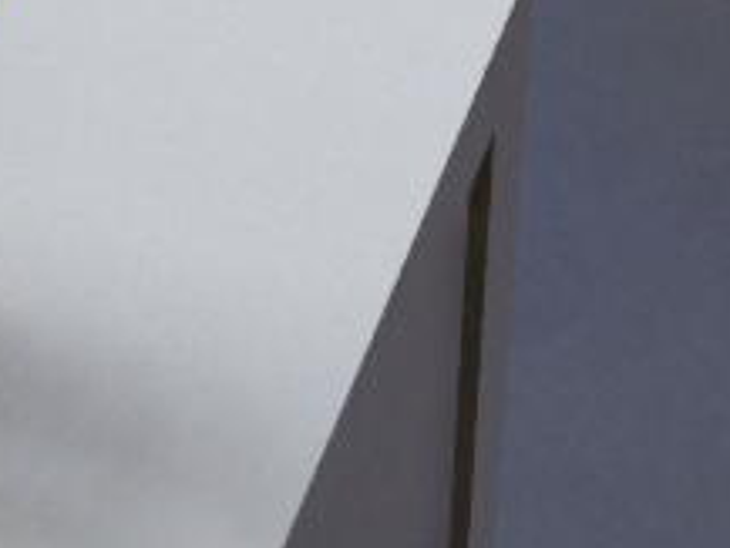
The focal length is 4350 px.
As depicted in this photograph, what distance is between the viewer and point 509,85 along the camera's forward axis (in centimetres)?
77.3

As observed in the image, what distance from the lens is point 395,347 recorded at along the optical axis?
72.8cm

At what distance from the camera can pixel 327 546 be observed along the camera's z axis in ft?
2.42

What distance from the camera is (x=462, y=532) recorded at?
85.9 centimetres

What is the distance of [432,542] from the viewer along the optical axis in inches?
33.17
